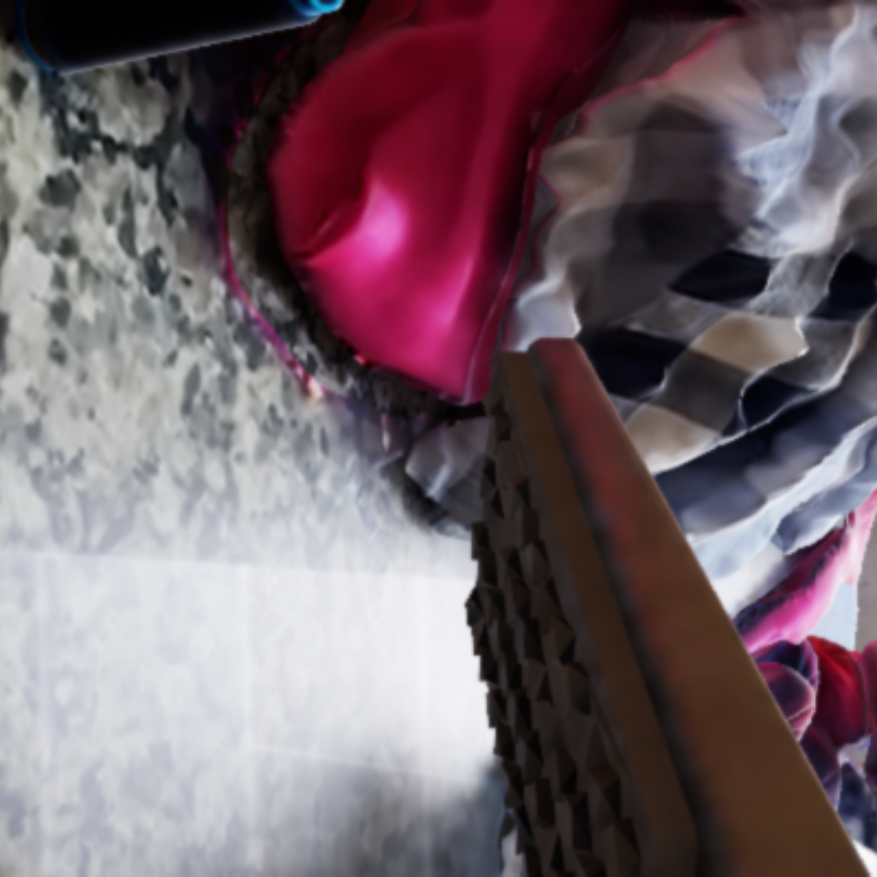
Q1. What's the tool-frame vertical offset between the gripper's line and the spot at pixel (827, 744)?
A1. Down by 25.5 centimetres.

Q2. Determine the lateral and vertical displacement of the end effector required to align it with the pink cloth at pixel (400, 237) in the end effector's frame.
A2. Right by 3.3 centimetres / down by 5.7 centimetres.

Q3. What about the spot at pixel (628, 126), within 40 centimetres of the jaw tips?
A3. Yes.

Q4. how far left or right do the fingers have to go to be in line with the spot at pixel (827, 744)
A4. Right by 18.1 centimetres.

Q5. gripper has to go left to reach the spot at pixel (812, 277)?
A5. No.

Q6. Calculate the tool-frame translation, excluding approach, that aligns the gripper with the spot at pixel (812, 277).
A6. Right by 12.2 centimetres / down by 7.0 centimetres.

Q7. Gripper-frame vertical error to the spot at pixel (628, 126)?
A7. Down by 3.6 centimetres.

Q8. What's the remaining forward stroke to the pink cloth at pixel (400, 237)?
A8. About 18.9 centimetres.

